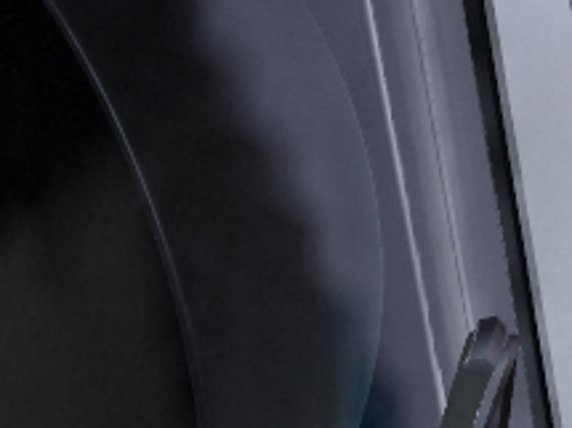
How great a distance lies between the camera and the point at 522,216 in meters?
0.248

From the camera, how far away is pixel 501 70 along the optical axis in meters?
0.243

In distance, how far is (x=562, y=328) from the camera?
0.255m

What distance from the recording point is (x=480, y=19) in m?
0.245

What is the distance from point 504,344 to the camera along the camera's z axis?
0.271 ft

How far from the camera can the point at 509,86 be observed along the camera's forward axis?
244 mm

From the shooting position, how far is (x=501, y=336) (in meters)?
0.083

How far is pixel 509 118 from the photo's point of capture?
24.5 cm

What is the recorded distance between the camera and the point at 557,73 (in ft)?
0.829
